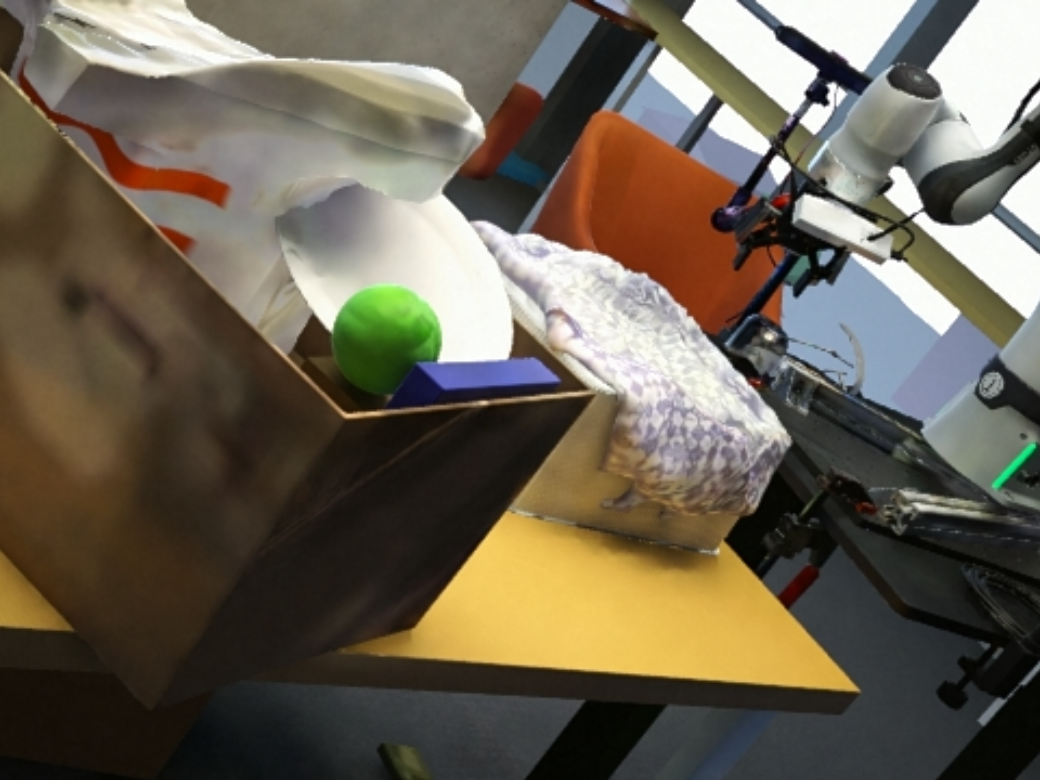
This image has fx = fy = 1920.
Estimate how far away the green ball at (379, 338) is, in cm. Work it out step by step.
Real span ≈ 7.7 cm
Opposite edges: (340, 368), (427, 303)
Span in the image = √((427 − 340)² + (368 − 303)²) = 109 px
Depth = focal length × real span ÷ span in the image = 1920 × 7.7 ÷ 109 = 135.6 cm
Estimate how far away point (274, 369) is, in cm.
122.8
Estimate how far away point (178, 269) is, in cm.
126.1
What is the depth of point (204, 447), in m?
1.261
